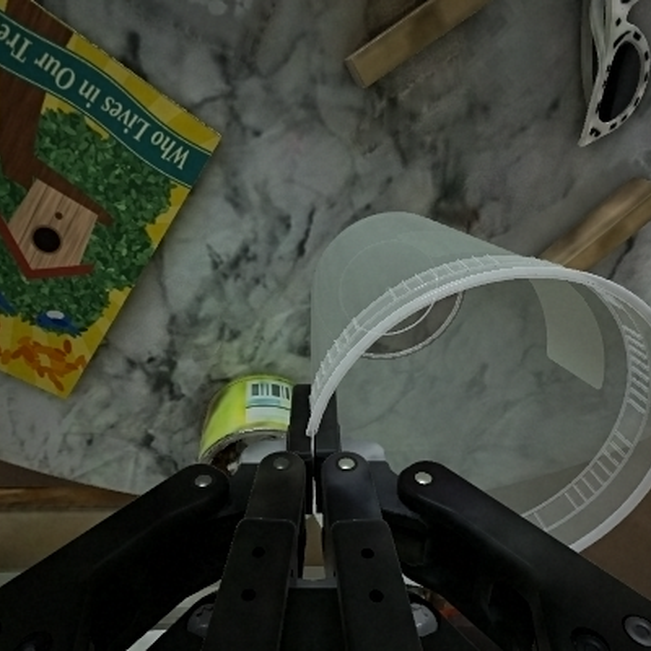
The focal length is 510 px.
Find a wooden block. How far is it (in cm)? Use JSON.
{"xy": [622, 218], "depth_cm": 30.0}
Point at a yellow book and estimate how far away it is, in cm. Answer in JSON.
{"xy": [48, 170], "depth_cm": 27.1}
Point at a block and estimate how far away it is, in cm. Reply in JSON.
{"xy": [417, 25], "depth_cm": 24.4}
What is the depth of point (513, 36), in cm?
27.4
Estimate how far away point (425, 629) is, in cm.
9.0
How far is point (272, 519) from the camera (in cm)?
10.4
